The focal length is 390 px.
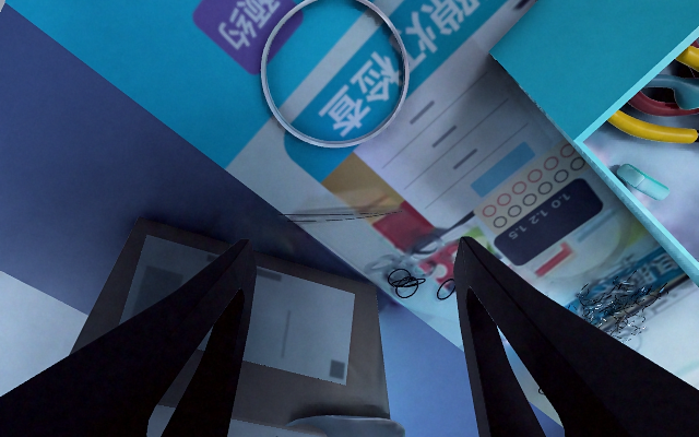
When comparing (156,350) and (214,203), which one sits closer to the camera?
(156,350)

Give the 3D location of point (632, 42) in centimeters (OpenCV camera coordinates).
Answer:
(10.8, -6.7, 15.0)

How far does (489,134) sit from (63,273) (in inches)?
12.70

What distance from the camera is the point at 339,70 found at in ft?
0.754

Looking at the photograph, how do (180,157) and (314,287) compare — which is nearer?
(180,157)

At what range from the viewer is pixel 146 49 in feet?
0.721

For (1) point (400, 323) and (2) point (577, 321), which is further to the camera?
(1) point (400, 323)

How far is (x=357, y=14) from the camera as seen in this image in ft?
0.706

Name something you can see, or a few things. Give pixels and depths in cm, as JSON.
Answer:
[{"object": "yellow handled needle nose pliers", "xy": [635, 130], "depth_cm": 23.9}, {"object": "green eraser", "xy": [634, 175], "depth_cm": 24.7}, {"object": "thin grey ring", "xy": [377, 130], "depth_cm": 24.3}]

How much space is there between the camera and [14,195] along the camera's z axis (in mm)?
262

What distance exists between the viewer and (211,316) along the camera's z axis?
0.088 meters

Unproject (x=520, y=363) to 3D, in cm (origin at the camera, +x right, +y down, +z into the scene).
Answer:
(16.1, 13.6, 37.0)

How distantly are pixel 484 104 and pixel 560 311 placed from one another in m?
0.196

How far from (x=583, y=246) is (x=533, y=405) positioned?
0.201 metres

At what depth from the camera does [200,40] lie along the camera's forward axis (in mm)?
219

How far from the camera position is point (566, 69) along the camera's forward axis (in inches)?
6.76

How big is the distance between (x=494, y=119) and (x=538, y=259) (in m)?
0.125

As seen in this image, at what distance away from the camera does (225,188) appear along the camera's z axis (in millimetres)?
266
